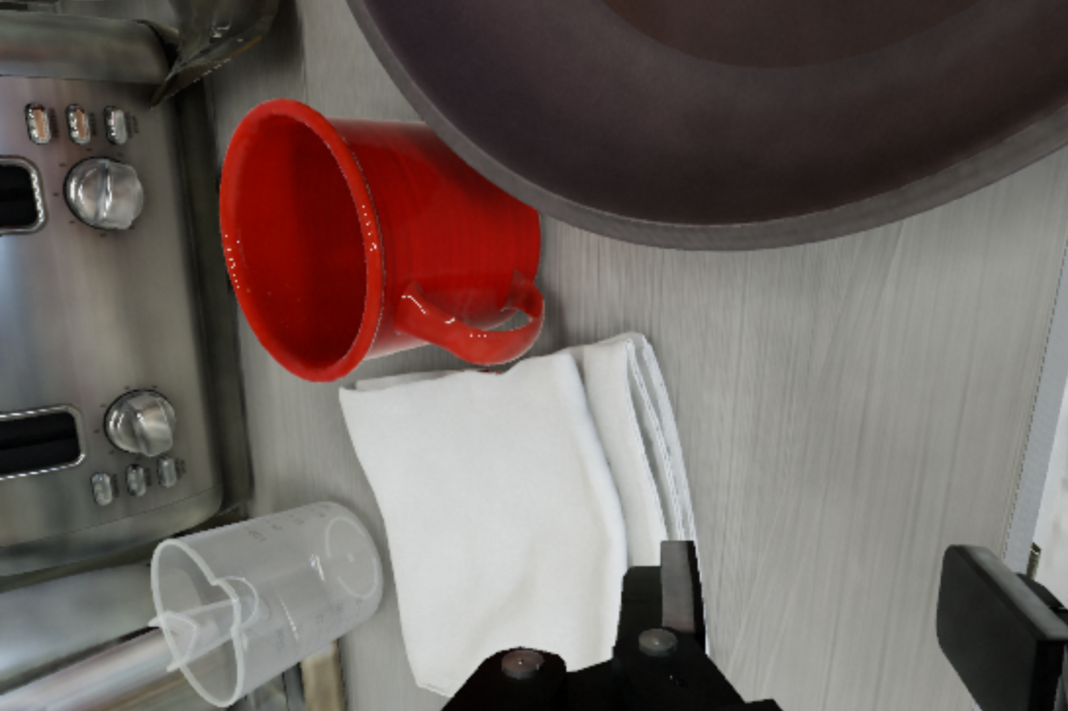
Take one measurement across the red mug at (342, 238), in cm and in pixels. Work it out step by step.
Physical span: about 11.4 cm
Edge pixels: (223, 244), (540, 229)
Span in pixels = sqrt((540 - 223)^2 + (244 - 229)^2) = 317 px
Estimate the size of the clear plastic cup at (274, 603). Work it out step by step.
Physical span: about 11.0 cm
Edge pixels: (162, 631), (381, 577)
Span in pixels = sqrt((381 - 162)^2 + (631 - 577)^2) = 226 px
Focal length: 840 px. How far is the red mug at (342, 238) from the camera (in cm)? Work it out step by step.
Depth = focal length * physical span / span in pixels = 840 * 11.4 / 317 = 30.2 cm
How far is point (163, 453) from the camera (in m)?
0.453
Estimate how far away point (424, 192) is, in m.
0.270
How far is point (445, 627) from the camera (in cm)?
38.1
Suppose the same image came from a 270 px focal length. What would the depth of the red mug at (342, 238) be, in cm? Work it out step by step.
Depth = focal length * physical span / span in pixels = 270 * 11.4 / 317 = 9.7 cm
